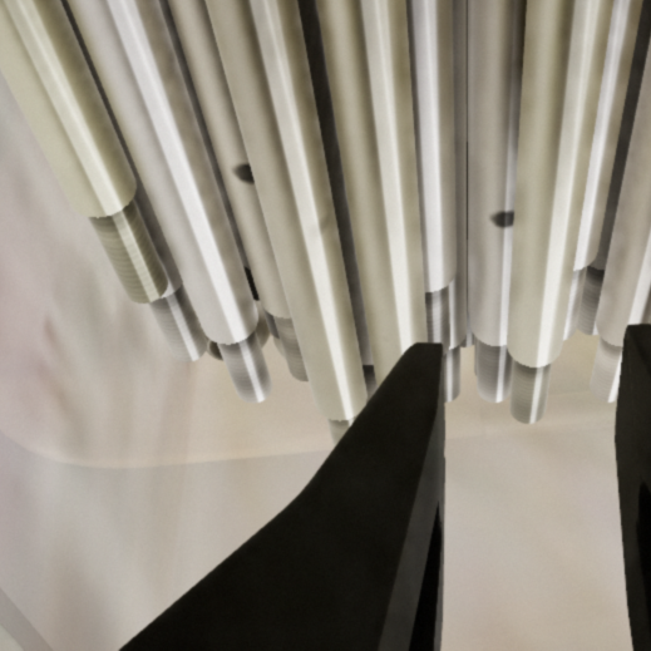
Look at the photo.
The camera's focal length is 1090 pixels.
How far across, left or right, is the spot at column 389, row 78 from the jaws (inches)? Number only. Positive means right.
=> -0.5
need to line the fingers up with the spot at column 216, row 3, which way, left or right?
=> left
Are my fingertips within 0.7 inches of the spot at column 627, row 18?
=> no
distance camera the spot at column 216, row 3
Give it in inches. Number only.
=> 3.7
